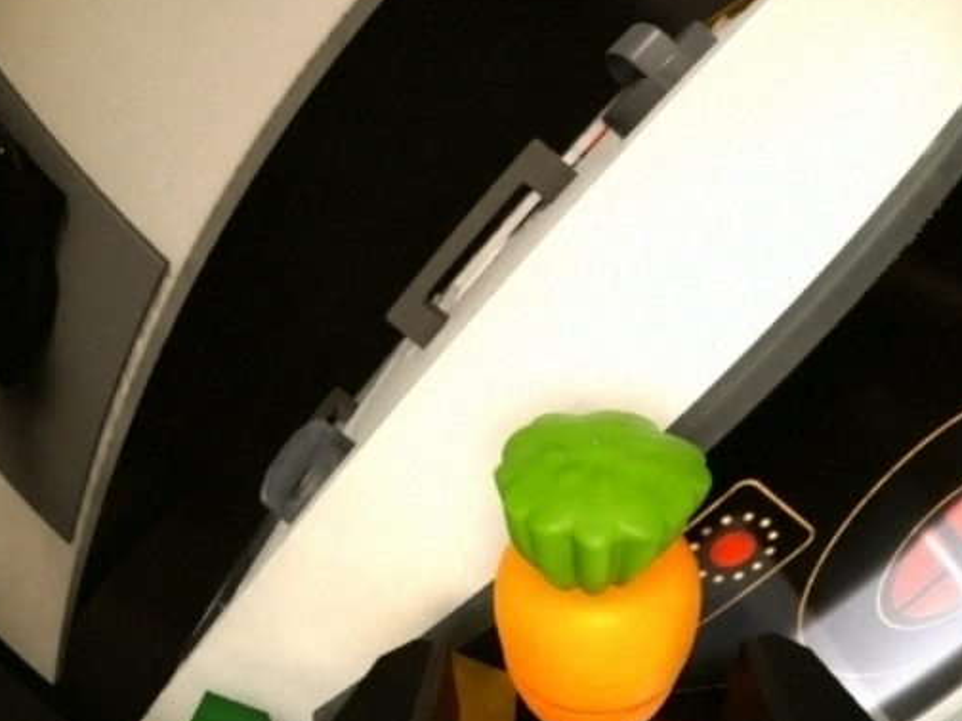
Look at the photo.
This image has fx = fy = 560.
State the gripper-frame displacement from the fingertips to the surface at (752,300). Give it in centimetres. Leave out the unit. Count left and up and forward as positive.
-2.9, 6.5, 2.7
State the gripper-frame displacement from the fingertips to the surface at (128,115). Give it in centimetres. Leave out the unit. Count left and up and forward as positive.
20.9, 13.4, 14.1
